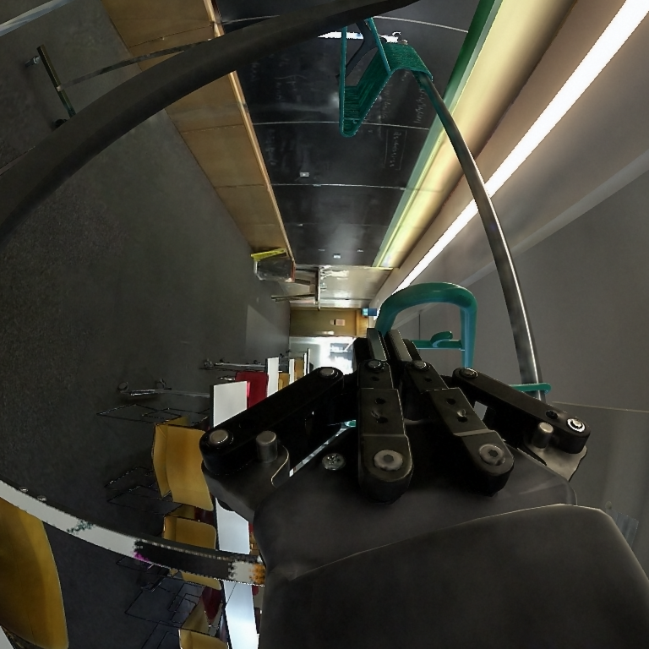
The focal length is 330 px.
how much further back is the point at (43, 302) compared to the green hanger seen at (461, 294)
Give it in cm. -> My estimate is 101.6 cm.
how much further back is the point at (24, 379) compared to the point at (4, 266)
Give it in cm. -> My estimate is 13.4 cm.
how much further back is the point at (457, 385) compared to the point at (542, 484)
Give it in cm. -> My estimate is 5.0 cm.
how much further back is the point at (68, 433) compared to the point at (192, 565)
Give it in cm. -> My estimate is 105.6 cm.
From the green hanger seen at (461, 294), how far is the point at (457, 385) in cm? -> That's roughly 3.8 cm.
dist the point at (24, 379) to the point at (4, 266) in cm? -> Approximately 50.6 cm.
